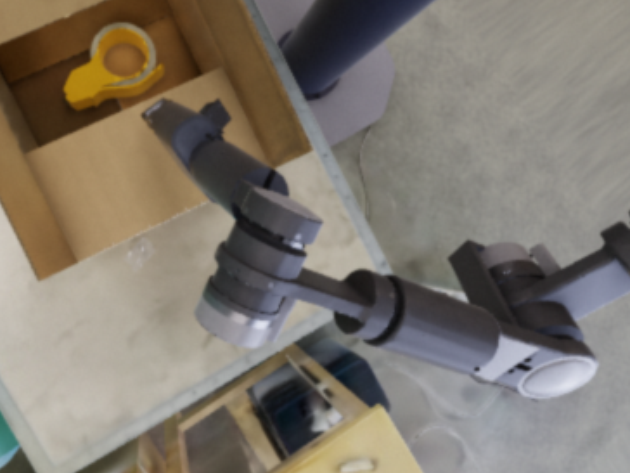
**Question:** How far is the yellow tape dispenser @ (x=89, y=75) to pixel (x=482, y=99)?
**Answer:** 1.39 metres.

**Question:** Depth of the yellow tape dispenser @ (x=89, y=75) from the viewer?
**Answer:** 0.77 metres.

**Question:** Can you tell me which is farther away, pixel (x=374, y=361) or pixel (x=128, y=470)?
**Answer:** Pixel (x=374, y=361).

**Question:** Estimate the extra distance from the camera to pixel (x=224, y=97) compared with pixel (x=502, y=285).
**Answer:** 0.14 metres.

**Question:** Less than 4.3 metres between the lens and pixel (x=475, y=7)?
**Answer:** Yes.

